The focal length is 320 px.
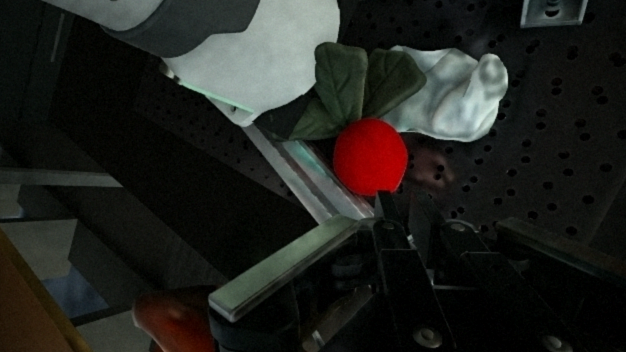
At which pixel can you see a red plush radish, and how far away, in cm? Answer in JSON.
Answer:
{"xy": [339, 76], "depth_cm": 26.9}

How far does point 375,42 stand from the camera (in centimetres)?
32.2

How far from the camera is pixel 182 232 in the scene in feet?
1.560

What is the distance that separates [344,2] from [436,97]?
0.383ft

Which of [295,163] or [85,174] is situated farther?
[85,174]

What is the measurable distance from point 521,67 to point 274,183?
26.4 cm

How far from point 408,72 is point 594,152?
14.9 cm

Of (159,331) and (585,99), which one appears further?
(159,331)

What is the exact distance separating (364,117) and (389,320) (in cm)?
23.4

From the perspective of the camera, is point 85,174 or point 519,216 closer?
point 519,216

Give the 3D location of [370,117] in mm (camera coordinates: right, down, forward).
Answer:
(53, -54, 291)

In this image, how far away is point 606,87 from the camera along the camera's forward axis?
0.227m

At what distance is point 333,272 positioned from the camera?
0.393 ft

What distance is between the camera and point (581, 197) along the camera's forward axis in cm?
23.0

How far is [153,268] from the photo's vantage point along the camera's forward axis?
1.729 meters

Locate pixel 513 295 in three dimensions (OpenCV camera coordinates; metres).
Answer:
(0.050, 0.030, 0.079)

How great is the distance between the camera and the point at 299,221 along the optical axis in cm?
37.0

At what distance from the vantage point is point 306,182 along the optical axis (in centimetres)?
31.9
